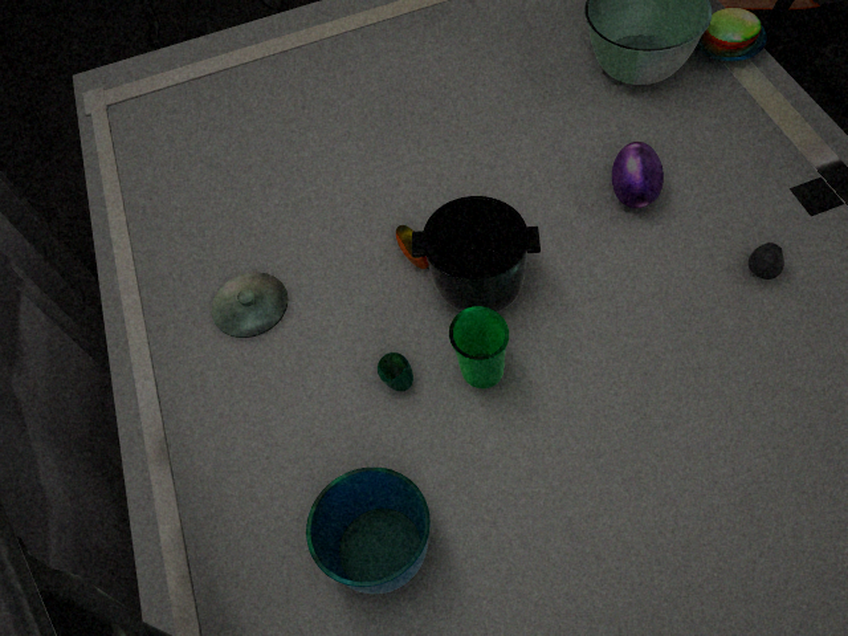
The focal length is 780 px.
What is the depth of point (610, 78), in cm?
106.9
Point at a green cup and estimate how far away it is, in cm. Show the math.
Location: (480, 353)
Edge pixels: (478, 306), (478, 388)
Apparent size = 388 - 306 = 82 px
Real size: about 9.0 cm
Depth = focal length * real size / apparent size = 780 * 9.0 / 82 = 85.6 cm
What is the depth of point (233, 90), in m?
1.13
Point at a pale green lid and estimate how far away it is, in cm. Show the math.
Location: (240, 314)
Edge pixels: (212, 304), (287, 304)
Apparent size = 287 - 212 = 75 px
Real size: about 9.1 cm
Depth = focal length * real size / apparent size = 780 * 9.1 / 75 = 94.6 cm
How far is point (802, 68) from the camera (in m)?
2.13
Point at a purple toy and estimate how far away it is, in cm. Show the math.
Location: (631, 187)
Edge pixels: (637, 142), (637, 208)
Apparent size = 208 - 142 = 66 px
Real size: about 7.8 cm
Depth = focal length * real size / apparent size = 780 * 7.8 / 66 = 92.2 cm
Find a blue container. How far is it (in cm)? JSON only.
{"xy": [376, 510], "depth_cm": 77.1}
